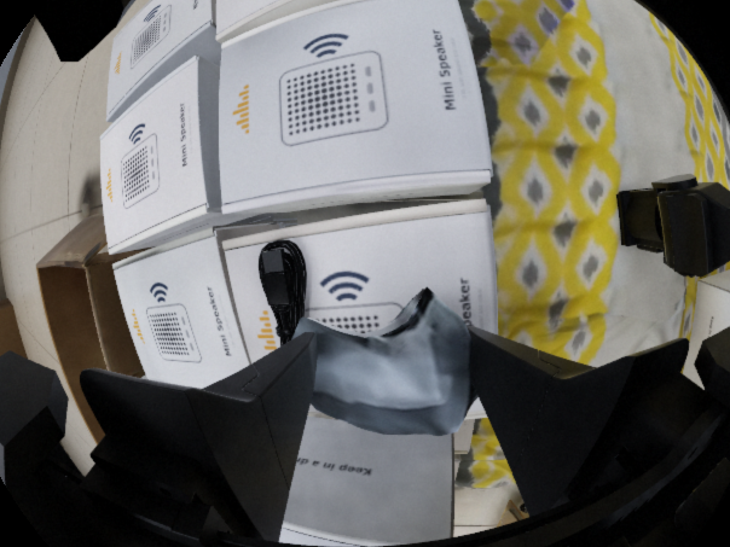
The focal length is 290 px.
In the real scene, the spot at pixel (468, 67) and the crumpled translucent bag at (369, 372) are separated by 154 mm, point to point.
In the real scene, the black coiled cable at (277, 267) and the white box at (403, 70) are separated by 125 mm, point to point.
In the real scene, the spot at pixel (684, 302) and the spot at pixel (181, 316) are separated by 589 mm, point to point.
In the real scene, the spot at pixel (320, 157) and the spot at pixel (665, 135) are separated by 439 mm, point to point.
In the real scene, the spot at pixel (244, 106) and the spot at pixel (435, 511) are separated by 243 mm, point to point.
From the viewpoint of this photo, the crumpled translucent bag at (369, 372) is 104 mm away.
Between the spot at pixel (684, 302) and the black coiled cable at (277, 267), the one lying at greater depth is the spot at pixel (684, 302).
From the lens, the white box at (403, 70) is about 126 mm away.
